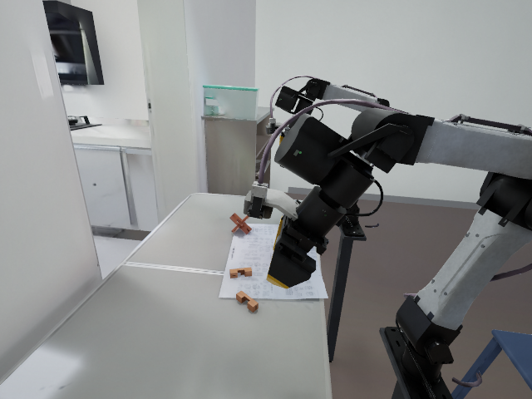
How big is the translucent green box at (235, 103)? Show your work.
Actual size ≈ 30.3 cm
Endpoints: (203, 102), (257, 105)
Size in the image = √((257 − 203)² + (105 − 102)²) = 54 px
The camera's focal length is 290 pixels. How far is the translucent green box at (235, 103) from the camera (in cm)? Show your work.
Depth = focal length × actual size ÷ size in the image = 290 × 30.3 ÷ 54 = 162.7 cm
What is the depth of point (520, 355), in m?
0.93
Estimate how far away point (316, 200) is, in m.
0.39
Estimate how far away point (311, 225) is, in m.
0.39
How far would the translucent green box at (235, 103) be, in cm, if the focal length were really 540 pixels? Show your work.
Depth = focal length × actual size ÷ size in the image = 540 × 30.3 ÷ 54 = 303.0 cm
